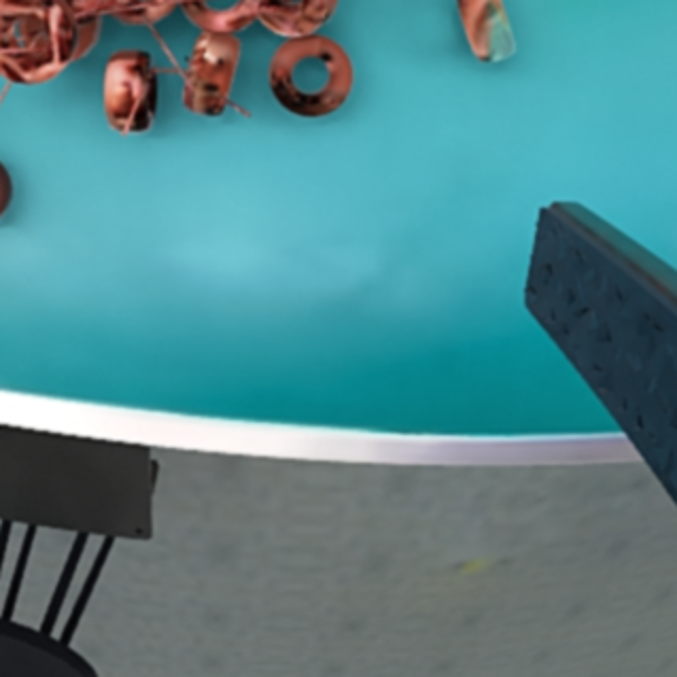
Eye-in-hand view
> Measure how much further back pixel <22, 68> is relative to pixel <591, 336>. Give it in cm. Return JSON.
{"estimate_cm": 5.3}
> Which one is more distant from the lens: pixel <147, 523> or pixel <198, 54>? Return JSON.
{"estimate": "pixel <147, 523>"}
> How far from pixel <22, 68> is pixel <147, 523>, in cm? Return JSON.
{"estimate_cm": 82.5}
